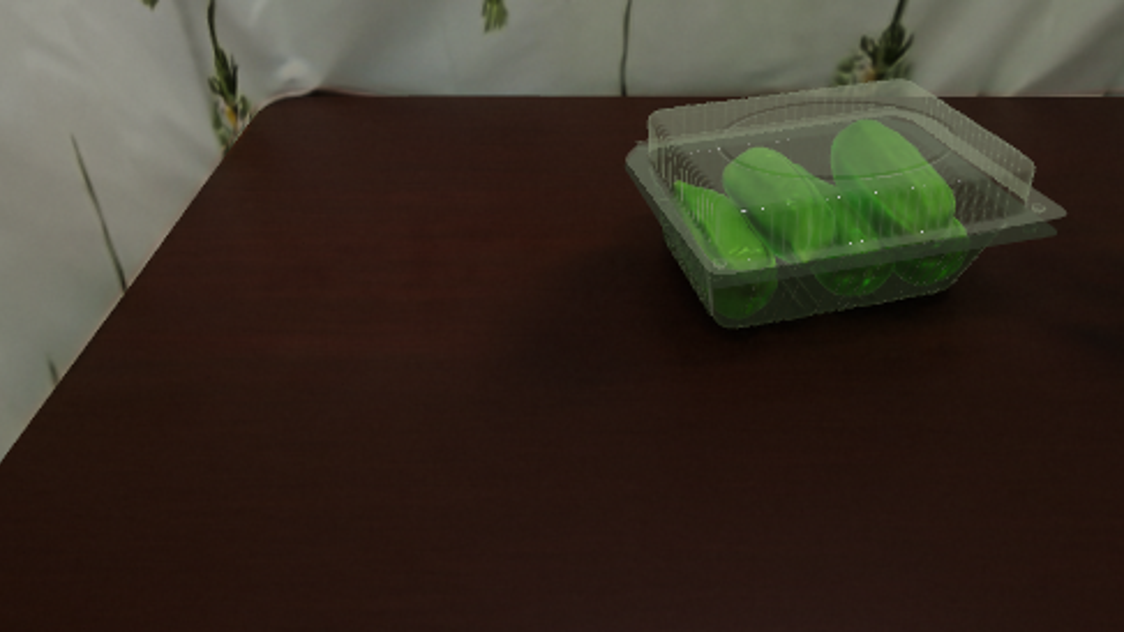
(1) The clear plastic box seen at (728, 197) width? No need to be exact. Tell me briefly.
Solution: Somewhere near 9 in.
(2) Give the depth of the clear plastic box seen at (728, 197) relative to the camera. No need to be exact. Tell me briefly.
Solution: Somewhere near 17 in.
